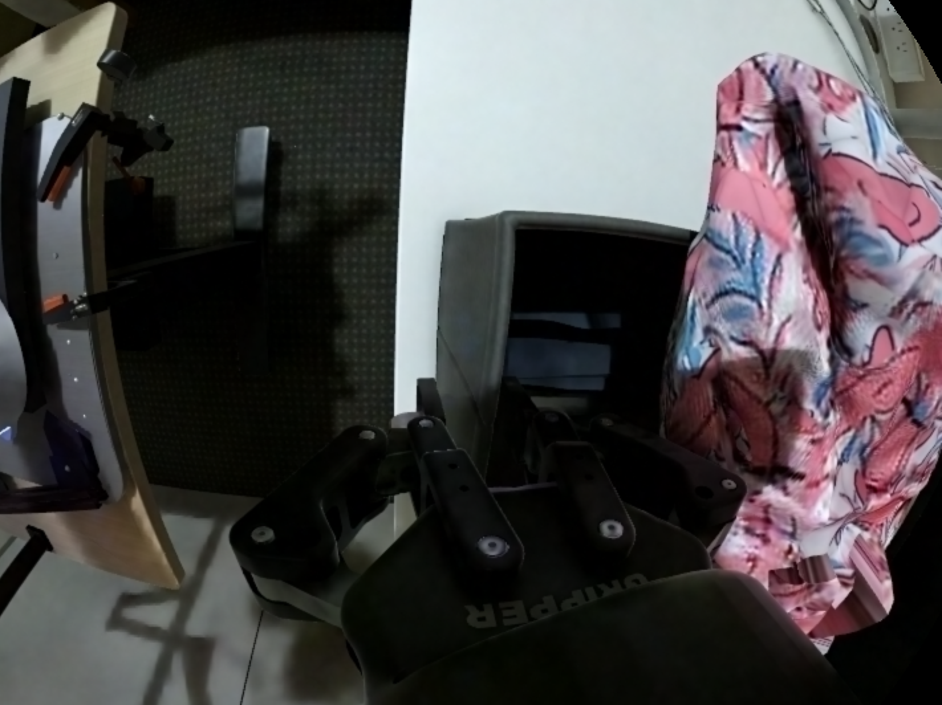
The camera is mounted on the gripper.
Q: gripper to the surface at [495, 460]: go left or go right?
A: right
Q: how far forward must the claw go to be level with the surface at [437, 54]
Measure in millimetres.
A: 97
Q: camera to the surface at [557, 47] distance pls
Measure in millimetres.
A: 204
Q: Test item: indicate whether the surface at [557, 47] is located left or right of the gripper.
A: right
Q: How far must the end effector move forward until its tips are level with the surface at [495, 460] in millimetres?
A: 41
Q: From the camera's perspective on the wrist, up or down to point at the surface at [557, 47]?
A: up
